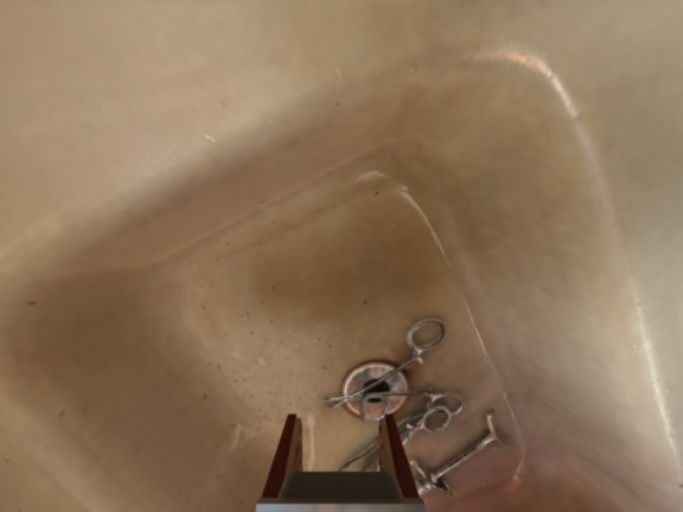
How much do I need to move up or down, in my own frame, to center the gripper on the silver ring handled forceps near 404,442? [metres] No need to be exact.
Looks like 0.12 metres down.
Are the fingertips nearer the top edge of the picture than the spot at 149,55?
No.
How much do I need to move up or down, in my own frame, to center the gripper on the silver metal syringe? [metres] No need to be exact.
Looks like 0.16 metres down.
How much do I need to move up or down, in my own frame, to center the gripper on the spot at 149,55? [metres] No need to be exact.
Looks like 0.15 metres up.
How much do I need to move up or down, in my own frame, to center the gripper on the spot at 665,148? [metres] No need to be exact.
Looks like 0.12 metres up.
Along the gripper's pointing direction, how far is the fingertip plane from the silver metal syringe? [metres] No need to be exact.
Something like 0.14 metres.
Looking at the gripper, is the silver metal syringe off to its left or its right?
Right, no doubt.
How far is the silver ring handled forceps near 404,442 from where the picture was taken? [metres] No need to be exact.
0.30 metres, roughly.
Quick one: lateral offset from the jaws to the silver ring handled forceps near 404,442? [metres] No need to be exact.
It comes to 0.06 metres right.
